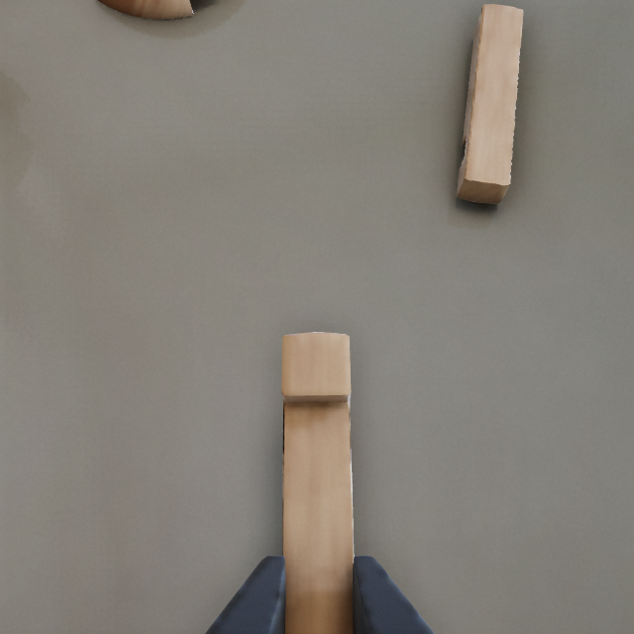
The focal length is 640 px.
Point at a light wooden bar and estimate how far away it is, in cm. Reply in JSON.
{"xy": [489, 184], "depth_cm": 15.7}
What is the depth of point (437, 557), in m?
0.137
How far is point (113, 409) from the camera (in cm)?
14.7
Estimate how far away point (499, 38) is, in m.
0.173
